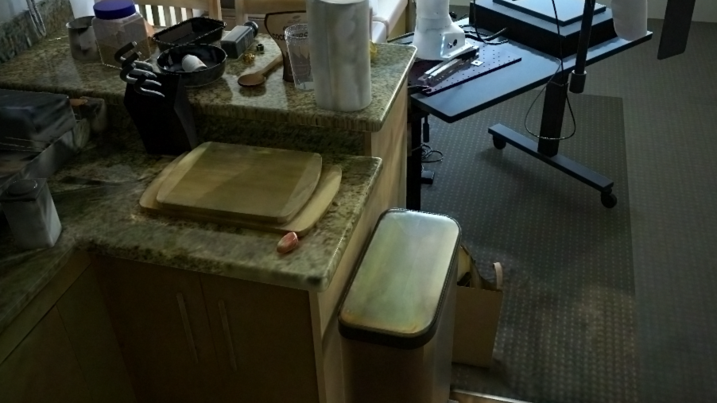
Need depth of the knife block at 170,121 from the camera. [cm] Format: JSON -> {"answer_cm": 177}
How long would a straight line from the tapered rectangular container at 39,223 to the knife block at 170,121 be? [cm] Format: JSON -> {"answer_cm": 42}
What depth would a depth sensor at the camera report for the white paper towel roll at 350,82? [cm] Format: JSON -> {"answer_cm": 173}
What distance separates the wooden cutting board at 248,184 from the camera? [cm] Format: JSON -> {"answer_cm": 167}
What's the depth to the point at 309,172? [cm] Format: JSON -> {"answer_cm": 171}
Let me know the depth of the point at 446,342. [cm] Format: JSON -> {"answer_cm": 188}
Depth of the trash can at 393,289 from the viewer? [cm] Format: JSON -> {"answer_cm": 166}
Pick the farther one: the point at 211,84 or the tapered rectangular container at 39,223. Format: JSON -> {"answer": "point at 211,84"}
